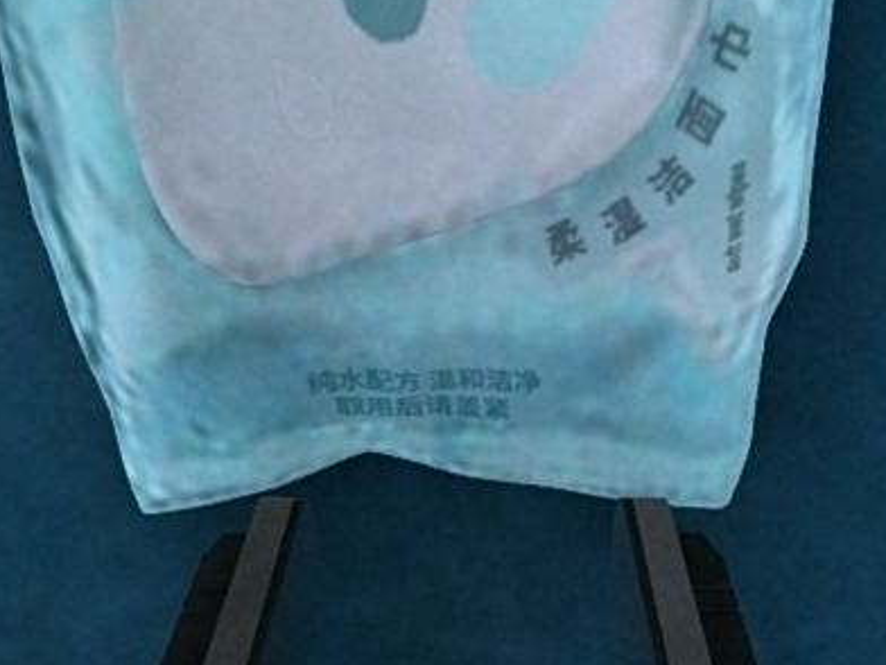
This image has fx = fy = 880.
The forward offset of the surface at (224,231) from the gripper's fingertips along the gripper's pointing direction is 1.6 cm.
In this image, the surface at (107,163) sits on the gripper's left.
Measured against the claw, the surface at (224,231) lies left.
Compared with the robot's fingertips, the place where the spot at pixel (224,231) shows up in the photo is higher.
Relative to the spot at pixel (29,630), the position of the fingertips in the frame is higher.
